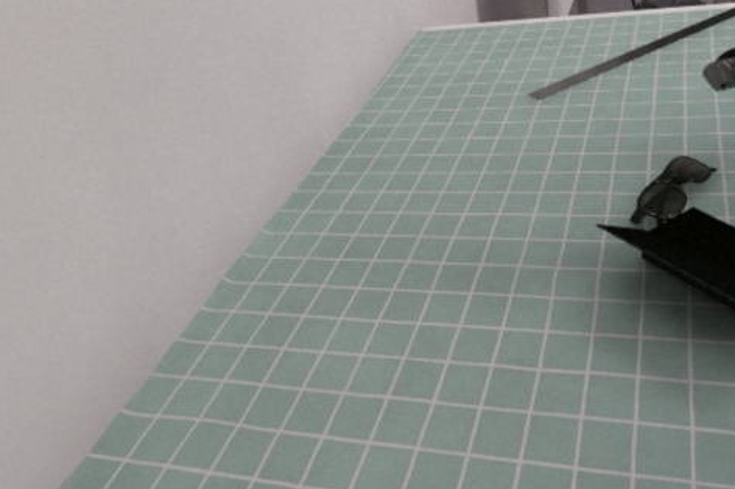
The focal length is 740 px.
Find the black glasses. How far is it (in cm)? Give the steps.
Pixel: (653, 203)
Edge pixels: (655, 178), (685, 206)
Apparent size = sqrt((685 - 655)^2 + (206 - 178)^2) = 41 px
Actual size: about 4.4 cm
Depth = focal length * actual size / apparent size = 740 * 4.4 / 41 = 79.4 cm
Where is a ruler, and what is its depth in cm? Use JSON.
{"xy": [561, 86], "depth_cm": 111.1}
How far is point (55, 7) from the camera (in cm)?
59.2
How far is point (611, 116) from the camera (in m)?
1.00
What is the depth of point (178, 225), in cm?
74.1
